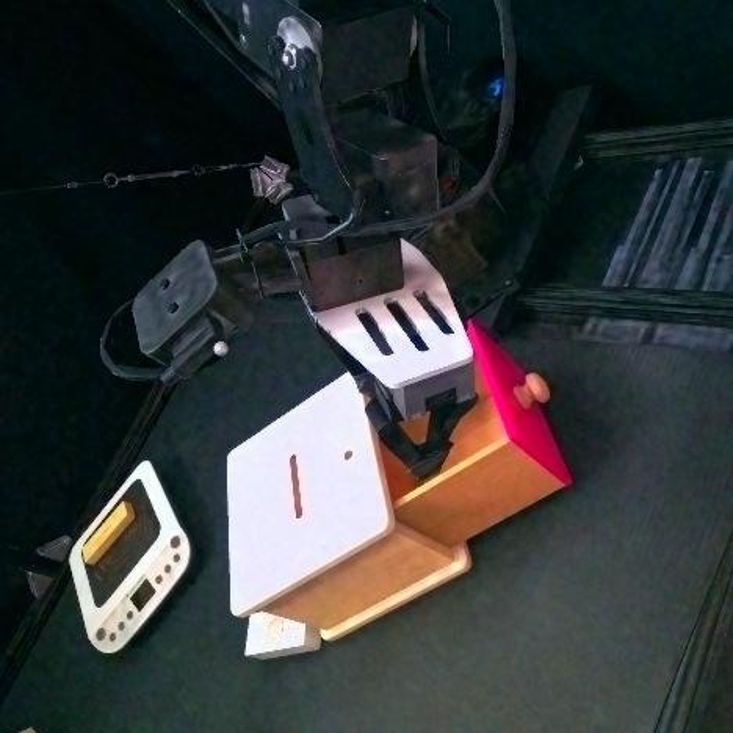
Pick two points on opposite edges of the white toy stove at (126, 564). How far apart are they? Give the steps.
Real size ≈ 15.8 cm
Opposite edges: (83, 619), (175, 504)
Size in pixels = √((175 − 83)² + (619 − 504)²) = 147 px
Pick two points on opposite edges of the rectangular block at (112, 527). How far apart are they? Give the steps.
Real size ≈ 7.8 cm
Opposite edges: (84, 560), (131, 506)
Size in pixels = √((131 − 84)² + (560 − 506)²) = 72 px
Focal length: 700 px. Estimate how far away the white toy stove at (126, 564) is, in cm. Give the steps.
Distance from the camera = focal length × real size / size in pixels = 700 × 15.8 / 147 = 75.2 cm
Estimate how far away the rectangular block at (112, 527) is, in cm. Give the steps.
Distance from the camera = focal length × real size / size in pixels = 700 × 7.8 / 72 = 75.8 cm
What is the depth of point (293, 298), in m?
0.879
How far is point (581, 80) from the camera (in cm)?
73.8
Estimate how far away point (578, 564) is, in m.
0.495
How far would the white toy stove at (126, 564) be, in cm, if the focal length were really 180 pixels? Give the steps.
Distance from the camera = focal length × real size / size in pixels = 180 × 15.8 / 147 = 19.3 cm
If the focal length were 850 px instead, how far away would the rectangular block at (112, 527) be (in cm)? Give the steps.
Distance from the camera = focal length × real size / size in pixels = 850 × 7.8 / 72 = 92.1 cm
